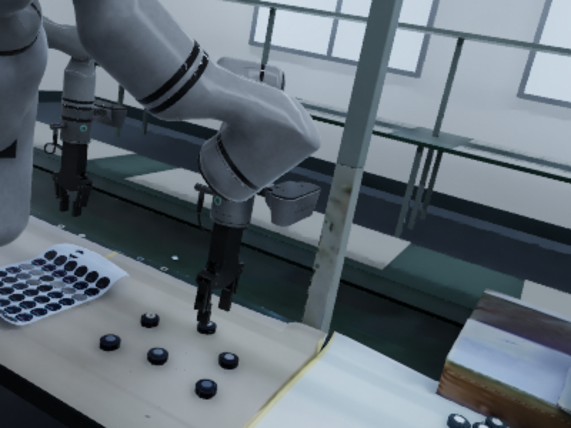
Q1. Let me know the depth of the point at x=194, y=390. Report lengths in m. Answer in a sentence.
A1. It's 0.7 m away.

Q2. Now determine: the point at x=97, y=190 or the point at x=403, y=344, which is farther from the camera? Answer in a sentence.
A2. I think the point at x=97, y=190.

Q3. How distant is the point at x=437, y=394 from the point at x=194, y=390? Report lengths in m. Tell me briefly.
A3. Roughly 0.4 m.

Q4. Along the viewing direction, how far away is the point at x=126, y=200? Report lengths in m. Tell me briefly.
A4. Close to 1.4 m.

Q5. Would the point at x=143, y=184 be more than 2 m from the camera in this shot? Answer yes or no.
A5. no

